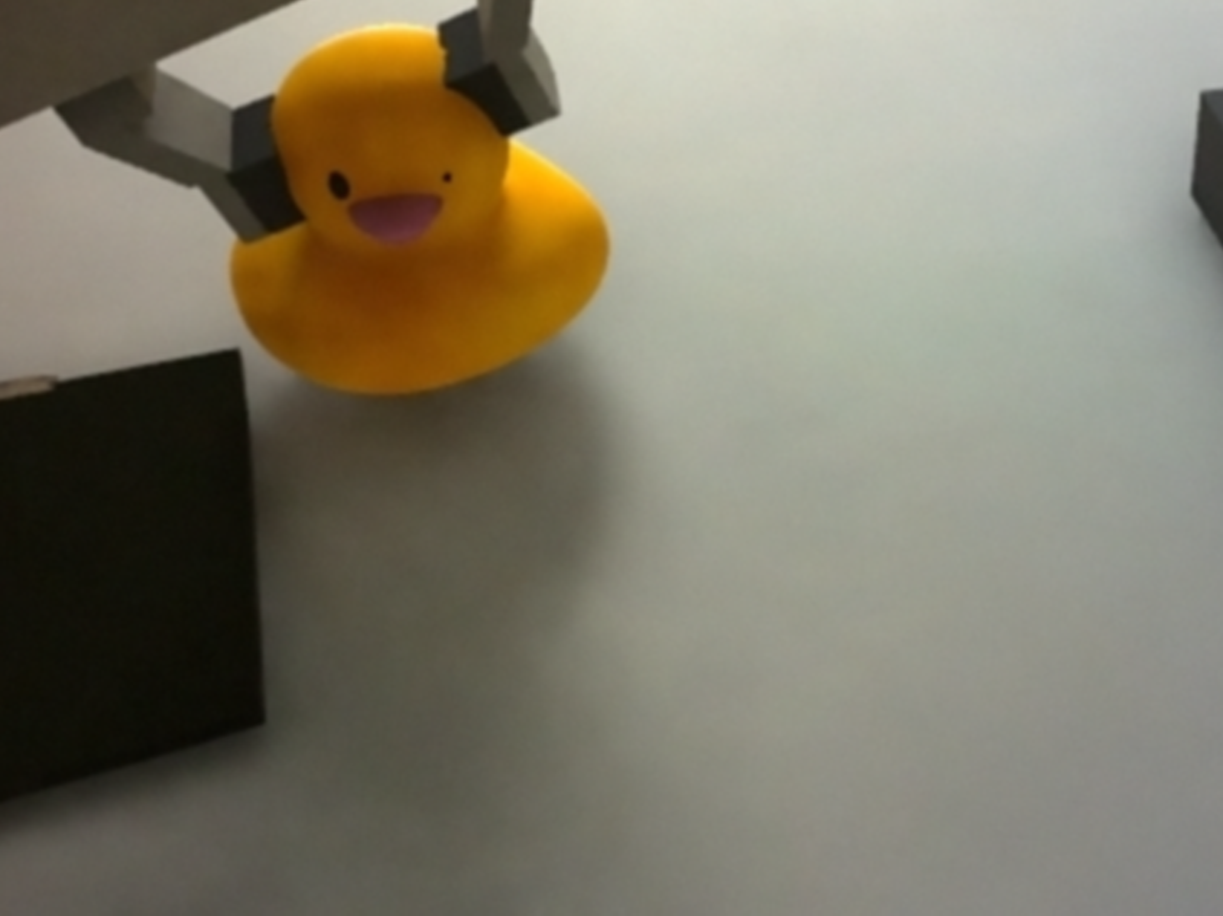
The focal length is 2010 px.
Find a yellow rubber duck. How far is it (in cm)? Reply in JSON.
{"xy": [365, 145], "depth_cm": 33.1}
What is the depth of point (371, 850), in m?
0.299
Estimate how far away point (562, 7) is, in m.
0.507
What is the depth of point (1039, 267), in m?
0.408
